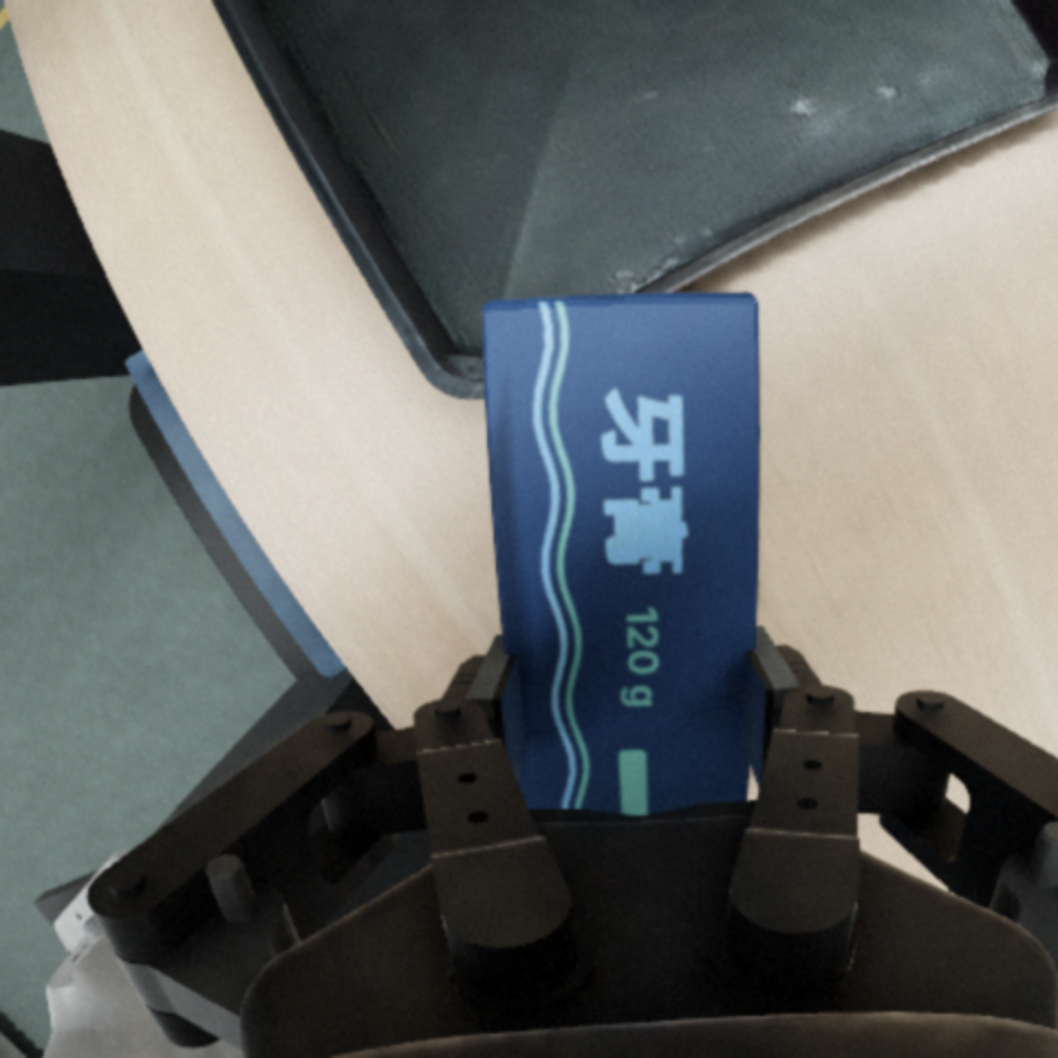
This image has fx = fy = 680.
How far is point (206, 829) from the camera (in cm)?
7.2
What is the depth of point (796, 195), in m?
0.210
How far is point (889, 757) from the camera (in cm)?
10.3
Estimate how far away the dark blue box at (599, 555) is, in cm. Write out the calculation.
Actual span: about 5.1 cm
Edges: (496, 559), (758, 549)
Span in the image = sqrt((758 - 496)^2 + (559 - 549)^2) = 262 px
Depth = focal length * actual span / span in the image = 680 * 5.1 / 262 = 13.2 cm
